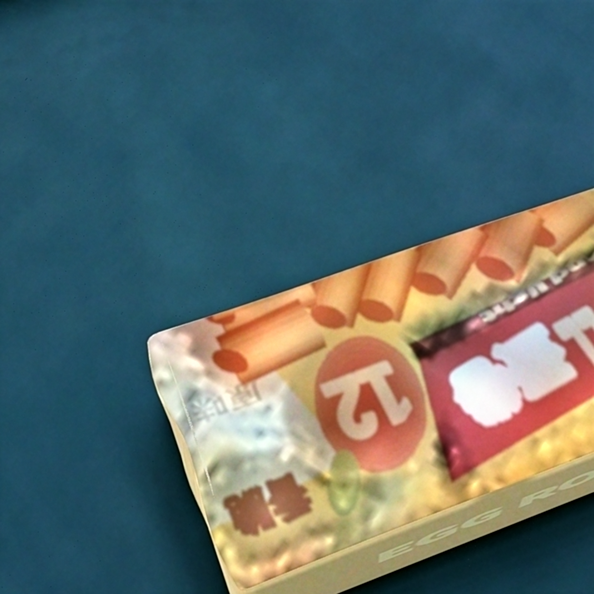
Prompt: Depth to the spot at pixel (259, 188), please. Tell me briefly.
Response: About 389 mm from the camera.

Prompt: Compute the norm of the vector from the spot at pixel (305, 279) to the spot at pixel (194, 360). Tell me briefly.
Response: Looks like 59 mm.

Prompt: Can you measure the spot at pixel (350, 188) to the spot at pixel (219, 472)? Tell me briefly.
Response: Somewhere around 103 mm.

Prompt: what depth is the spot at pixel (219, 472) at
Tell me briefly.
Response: Depth: 317 mm.

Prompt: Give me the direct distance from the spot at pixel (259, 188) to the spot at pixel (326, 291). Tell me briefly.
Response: The distance is about 64 mm.

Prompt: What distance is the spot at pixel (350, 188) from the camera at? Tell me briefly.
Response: Depth: 389 mm.

